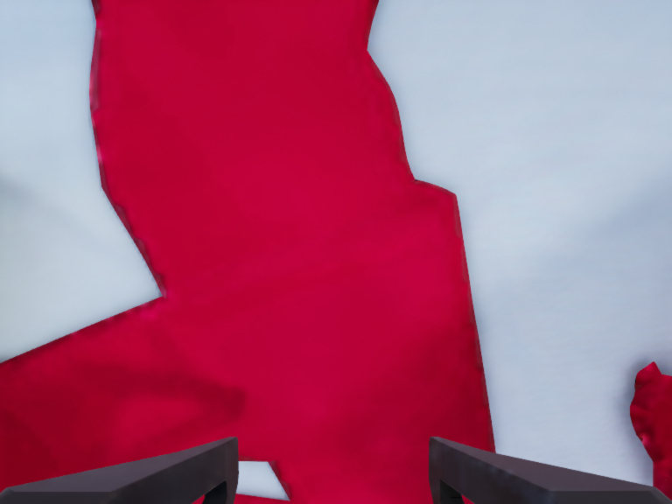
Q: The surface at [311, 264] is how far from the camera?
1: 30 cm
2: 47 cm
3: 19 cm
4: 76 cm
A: 3
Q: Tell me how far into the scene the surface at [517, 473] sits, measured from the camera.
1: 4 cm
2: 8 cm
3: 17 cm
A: 2
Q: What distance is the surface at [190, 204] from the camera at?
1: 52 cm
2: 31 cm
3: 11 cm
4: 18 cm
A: 4
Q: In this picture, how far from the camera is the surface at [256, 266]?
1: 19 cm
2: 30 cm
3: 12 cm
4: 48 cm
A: 1
